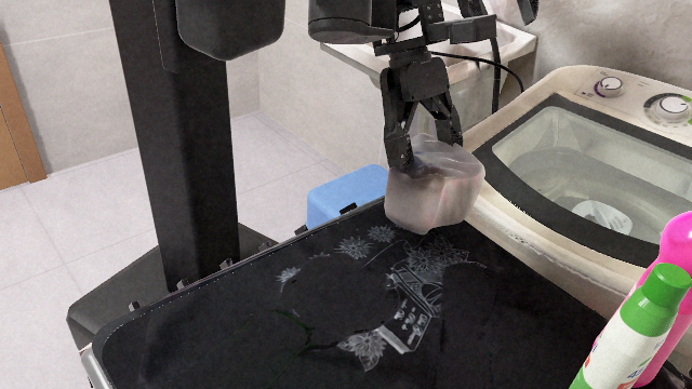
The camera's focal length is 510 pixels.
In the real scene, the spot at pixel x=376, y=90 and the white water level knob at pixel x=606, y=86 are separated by 102 centimetres, point to point.
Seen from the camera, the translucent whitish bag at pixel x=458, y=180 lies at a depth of 67 centimetres.
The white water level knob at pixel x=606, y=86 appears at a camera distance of 120 centimetres.
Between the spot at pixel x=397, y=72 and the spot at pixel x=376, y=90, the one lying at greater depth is the spot at pixel x=376, y=90.
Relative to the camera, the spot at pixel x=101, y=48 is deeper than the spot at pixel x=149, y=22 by 121 centimetres.
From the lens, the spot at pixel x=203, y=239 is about 124 centimetres away.
